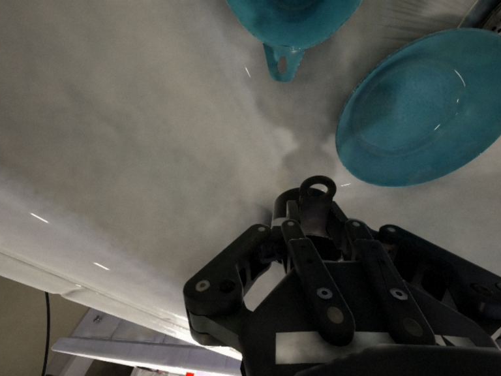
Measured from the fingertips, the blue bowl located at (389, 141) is 148 mm away.
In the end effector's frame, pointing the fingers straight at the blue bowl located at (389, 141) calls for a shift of 107 mm right and 46 mm up.
